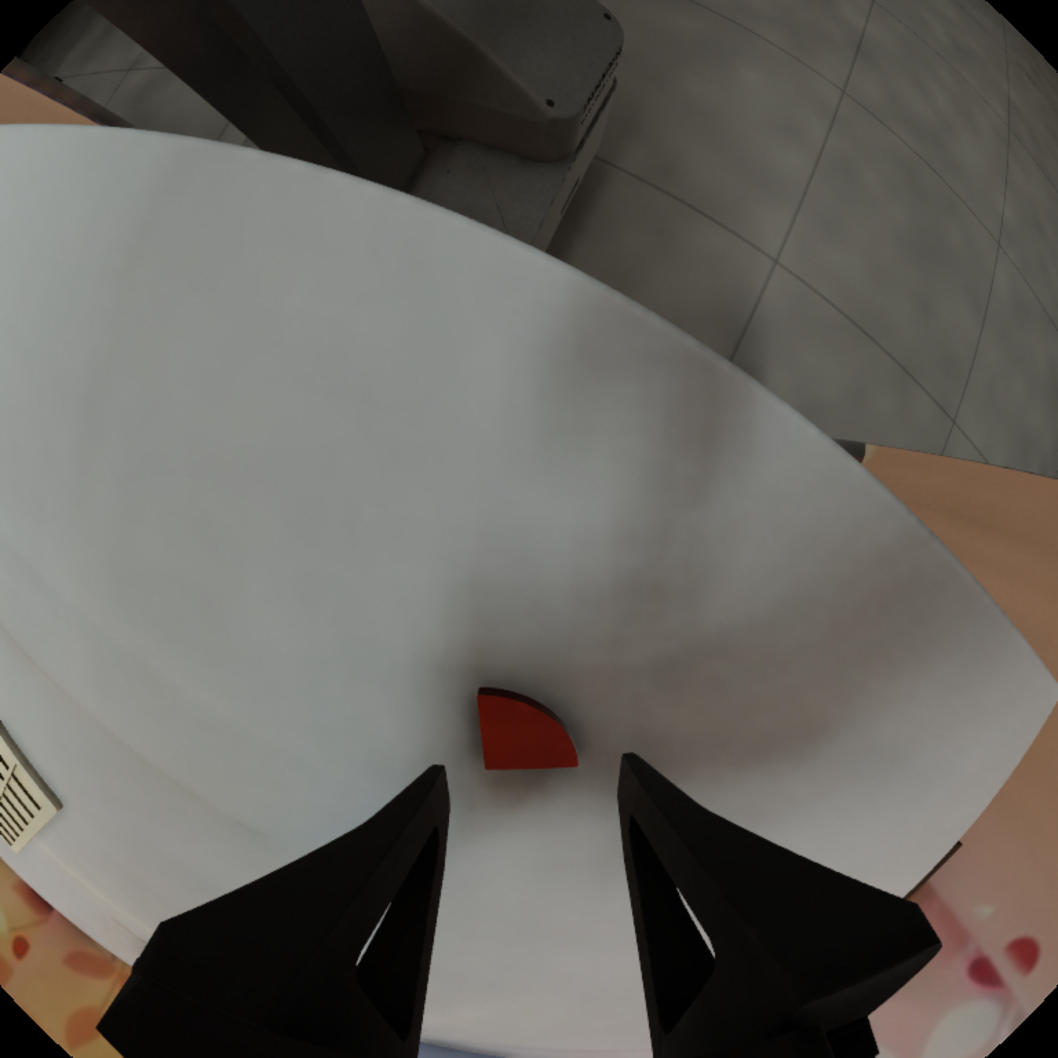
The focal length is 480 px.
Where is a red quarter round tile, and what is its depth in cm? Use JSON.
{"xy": [528, 741], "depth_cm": 11.4}
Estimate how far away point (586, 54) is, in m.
0.361
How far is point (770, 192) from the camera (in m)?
0.708
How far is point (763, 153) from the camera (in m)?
0.685
